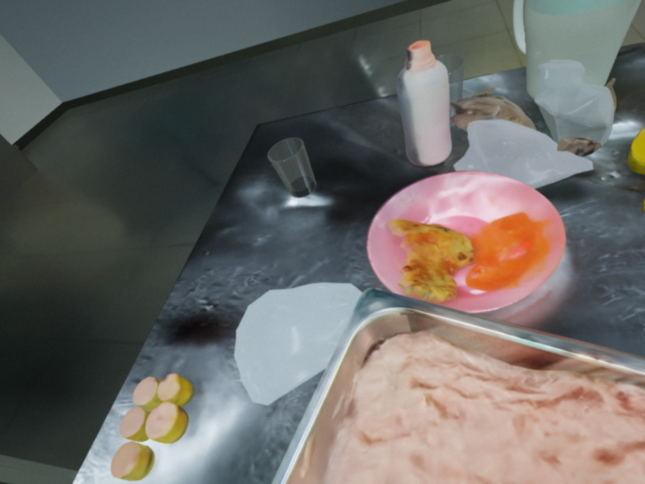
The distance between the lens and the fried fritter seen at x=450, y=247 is 0.437 meters.
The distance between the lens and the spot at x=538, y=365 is 0.307 meters.
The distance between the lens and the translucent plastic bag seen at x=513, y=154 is 0.471 meters.
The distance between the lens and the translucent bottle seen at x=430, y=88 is 0.487 meters.
